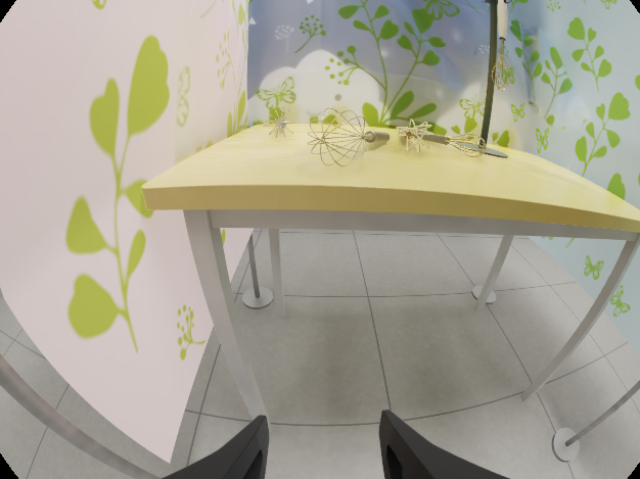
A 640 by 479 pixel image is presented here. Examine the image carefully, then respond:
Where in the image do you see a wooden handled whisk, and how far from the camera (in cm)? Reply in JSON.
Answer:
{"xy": [409, 132], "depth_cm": 48.2}

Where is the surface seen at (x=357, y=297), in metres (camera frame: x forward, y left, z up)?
(1.184, -0.169, -0.264)

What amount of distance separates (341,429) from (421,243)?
1254mm

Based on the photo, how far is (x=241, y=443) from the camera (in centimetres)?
6.3

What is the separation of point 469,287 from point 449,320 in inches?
12.07

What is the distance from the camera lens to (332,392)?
77.0cm

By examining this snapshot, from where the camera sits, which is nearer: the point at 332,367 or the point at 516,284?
the point at 332,367

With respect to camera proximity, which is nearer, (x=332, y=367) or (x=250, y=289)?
(x=332, y=367)

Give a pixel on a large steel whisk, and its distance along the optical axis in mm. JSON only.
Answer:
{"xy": [375, 136], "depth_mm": 382}

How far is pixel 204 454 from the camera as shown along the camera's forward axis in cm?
54.1

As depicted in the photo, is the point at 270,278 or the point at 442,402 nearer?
the point at 442,402

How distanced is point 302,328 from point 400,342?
1.279 feet

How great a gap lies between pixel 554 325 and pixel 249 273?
160.9 centimetres

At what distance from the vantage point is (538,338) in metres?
0.886

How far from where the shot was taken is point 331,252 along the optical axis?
4.947 feet

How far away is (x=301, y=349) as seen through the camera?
0.925 m

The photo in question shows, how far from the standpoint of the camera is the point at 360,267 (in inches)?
54.84

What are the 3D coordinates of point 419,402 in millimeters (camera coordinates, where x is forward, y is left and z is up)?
(719, -324, -535)

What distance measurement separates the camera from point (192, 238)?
296 millimetres

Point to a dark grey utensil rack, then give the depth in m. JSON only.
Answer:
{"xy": [493, 31], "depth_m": 0.396}
